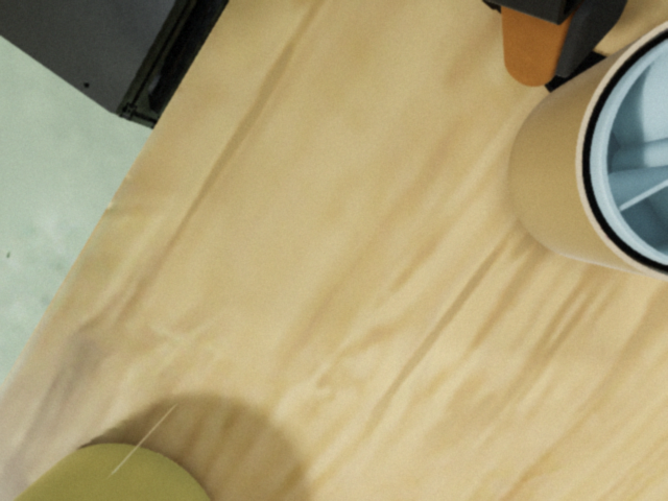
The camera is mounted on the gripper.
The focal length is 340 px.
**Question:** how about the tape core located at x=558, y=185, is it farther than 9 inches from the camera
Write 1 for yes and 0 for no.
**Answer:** 0

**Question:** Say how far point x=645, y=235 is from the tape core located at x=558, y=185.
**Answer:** About 2.2 inches.

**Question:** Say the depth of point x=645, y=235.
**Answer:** About 5.3 inches.

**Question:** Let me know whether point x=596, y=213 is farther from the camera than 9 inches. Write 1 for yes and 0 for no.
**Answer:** 0

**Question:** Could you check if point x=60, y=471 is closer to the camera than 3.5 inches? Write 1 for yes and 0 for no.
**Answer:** 0

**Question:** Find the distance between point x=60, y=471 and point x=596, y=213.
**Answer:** About 10.2 inches.

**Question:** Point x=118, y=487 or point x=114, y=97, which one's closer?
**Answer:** Point x=118, y=487.

